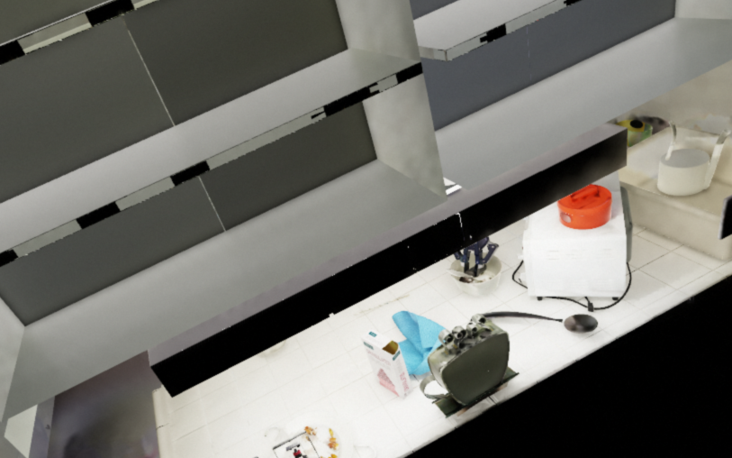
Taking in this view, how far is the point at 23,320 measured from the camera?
0.922 m

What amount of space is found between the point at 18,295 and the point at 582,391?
1.318 metres

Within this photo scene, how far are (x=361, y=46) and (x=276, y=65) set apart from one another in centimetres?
16.2

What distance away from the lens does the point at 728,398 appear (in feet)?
5.520

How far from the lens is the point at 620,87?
1112mm

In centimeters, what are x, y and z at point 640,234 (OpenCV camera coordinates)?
(77.5, 2.3, 156.7)

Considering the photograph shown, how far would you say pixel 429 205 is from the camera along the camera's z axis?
36.22 inches

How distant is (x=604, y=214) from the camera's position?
4.269 ft

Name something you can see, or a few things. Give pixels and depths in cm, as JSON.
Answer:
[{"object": "dark green clock", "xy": [463, 368], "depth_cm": 111.7}]

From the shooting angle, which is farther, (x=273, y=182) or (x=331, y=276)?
(x=273, y=182)

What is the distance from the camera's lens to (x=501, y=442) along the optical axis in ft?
4.173

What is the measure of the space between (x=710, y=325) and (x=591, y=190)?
19.95 inches

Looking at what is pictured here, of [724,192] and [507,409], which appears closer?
[507,409]

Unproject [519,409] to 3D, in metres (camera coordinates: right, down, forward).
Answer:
(0.360, 0.436, 1.244)

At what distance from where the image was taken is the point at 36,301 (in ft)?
3.019

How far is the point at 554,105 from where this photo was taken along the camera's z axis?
3.682 ft

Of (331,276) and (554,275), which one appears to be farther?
(554,275)

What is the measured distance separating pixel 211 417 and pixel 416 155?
3.054 feet
